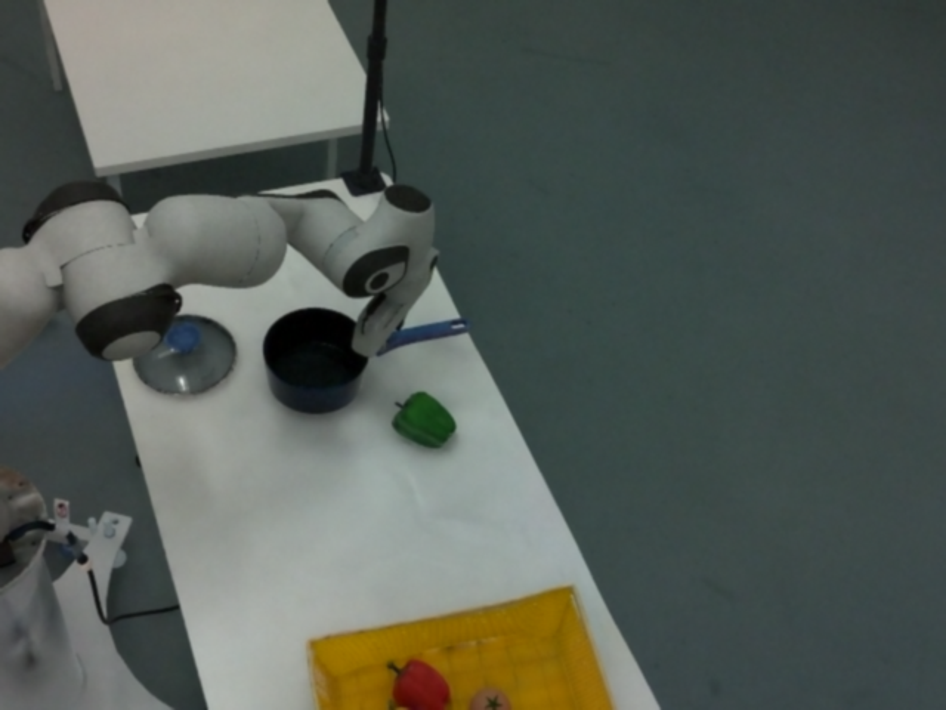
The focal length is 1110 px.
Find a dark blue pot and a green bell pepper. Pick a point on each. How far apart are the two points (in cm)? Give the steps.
Dark blue pot: pixel (312, 337), depth ≈ 192.5 cm
Green bell pepper: pixel (416, 419), depth ≈ 178.9 cm
Offset in the image plane ≈ 22.9 cm
Depth offset = 192.5 − 178.9 = 13.6 cm
Straight-line distance = √(offset in the image plane² + depth offset²) = √(22.9² + 13.6²) = 26.6 cm
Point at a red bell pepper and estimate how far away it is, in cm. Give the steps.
Location: (411, 679)
Edges: (393, 684), (447, 684)
Size in pixels = 447 − 393 = 54 px
Actual size ≈ 7.5 cm
Distance = focal length × actual size / size in pixels = 1110 × 7.5 / 54 = 154.2 cm
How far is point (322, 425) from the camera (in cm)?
183.3
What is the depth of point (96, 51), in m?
2.320
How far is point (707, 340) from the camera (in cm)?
307.5
